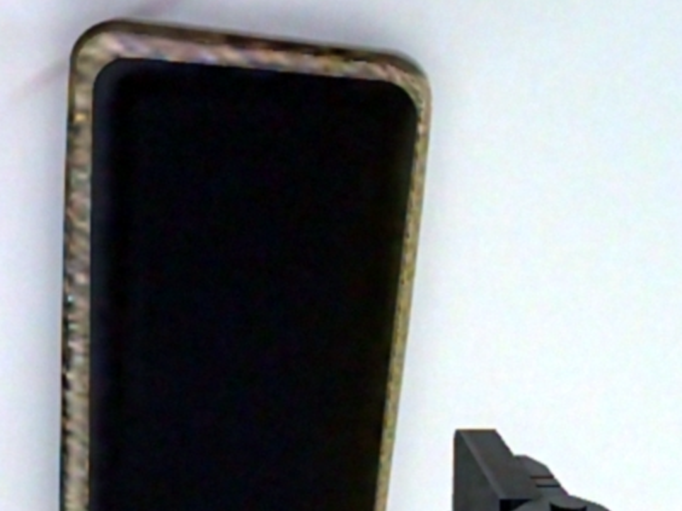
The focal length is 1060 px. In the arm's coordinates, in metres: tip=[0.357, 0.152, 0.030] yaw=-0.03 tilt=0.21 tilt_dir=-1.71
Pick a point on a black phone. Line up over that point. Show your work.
Black phone: pixel (210, 222)
Going straight down, the gripper lands at: (227, 386)
Offset right in the image ~ -0.003 m
Offset up in the image ~ 0.037 m
Image right, in the arm's axes = (cos(yaw), sin(yaw)) = (cos(-0.03), sin(-0.03)) = (1.000, -0.030)
Image up, in the arm's axes = (-sin(yaw), cos(yaw)) = (0.030, 1.000)
Move = offset right * image right + offset up * image up = -0.003 * (1.000, -0.030) + 0.037 * (0.030, 1.000) = (-0.002, 0.037) m
Goal = tip + move = (0.357, 0.152) + (-0.002, 0.037) = (0.355, 0.189) m
Length of the move = sqrt((-0.002)**2 + 0.037**2) = 0.037 m
Lined up before moving (within 0.02 m)? 0.037 >= 0.02, so no
